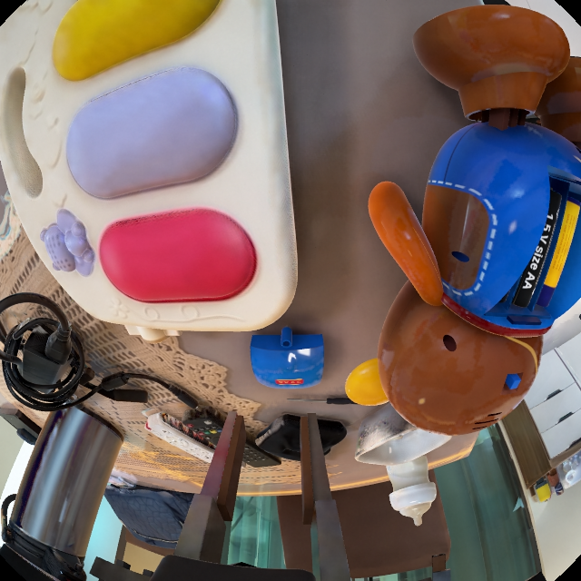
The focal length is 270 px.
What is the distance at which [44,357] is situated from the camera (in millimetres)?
162

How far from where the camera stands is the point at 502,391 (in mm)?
85

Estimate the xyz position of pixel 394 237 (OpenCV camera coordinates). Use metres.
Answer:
(0.041, -0.021, 0.100)

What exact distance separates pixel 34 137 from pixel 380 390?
9.00 inches

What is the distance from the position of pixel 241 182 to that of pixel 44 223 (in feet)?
0.392

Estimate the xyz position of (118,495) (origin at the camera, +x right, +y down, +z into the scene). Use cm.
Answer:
(-52.3, 62.3, 53.6)

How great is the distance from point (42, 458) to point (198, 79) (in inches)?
17.49

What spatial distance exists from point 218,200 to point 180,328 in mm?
78

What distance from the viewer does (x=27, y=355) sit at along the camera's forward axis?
0.154 meters

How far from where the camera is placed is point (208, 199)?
0.331ft

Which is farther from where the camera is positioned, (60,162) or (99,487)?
(99,487)

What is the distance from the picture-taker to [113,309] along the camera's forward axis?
5.37 inches

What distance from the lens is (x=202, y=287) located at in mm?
119

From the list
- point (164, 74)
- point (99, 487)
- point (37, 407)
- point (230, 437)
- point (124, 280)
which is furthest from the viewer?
point (99, 487)

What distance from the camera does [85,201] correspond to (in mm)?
99

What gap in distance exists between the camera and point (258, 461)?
0.972 ft

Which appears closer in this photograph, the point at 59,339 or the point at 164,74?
the point at 164,74
